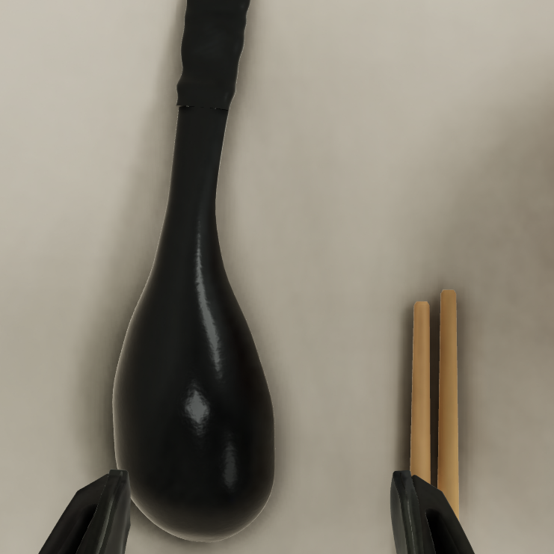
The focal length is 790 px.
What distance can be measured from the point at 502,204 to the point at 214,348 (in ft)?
0.289

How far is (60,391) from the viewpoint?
0.675 feet

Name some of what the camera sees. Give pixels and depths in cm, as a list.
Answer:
- wooden chopsticks (449, 451): 19.6 cm
- black spoon (183, 314): 17.8 cm

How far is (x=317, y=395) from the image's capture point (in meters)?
0.204

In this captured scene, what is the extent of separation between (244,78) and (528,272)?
93mm

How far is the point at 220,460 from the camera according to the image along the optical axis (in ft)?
0.592

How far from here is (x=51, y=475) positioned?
0.667 feet

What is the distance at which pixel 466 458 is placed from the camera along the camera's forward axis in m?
0.201

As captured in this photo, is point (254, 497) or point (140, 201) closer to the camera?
point (254, 497)

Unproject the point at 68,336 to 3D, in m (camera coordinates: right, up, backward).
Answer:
(-0.054, -0.015, -0.207)

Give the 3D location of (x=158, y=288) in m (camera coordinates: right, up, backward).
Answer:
(-0.027, -0.003, -0.181)

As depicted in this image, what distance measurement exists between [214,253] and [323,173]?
0.045 m

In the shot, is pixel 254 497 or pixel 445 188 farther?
pixel 445 188

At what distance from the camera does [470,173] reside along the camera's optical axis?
21.1 cm

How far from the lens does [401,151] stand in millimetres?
212

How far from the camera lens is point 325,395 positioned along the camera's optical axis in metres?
0.204

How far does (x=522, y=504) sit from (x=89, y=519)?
11.4cm
